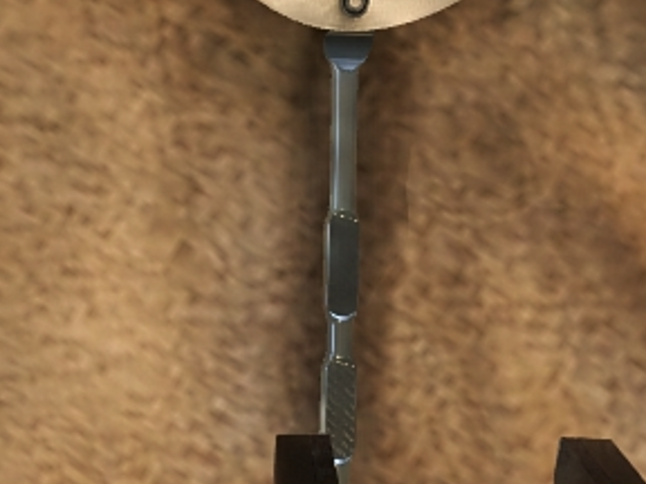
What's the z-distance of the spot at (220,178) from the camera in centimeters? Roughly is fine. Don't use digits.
twenty-three centimetres
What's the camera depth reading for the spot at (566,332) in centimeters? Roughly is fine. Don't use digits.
twenty-four centimetres
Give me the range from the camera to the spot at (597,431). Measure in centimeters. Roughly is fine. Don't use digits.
twenty-four centimetres
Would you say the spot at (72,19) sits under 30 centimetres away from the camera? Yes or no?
yes
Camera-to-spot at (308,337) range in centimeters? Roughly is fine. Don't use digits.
twenty-four centimetres
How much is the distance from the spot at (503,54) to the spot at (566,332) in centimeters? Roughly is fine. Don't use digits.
five centimetres
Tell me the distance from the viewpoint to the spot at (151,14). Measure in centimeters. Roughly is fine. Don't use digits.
twenty-three centimetres
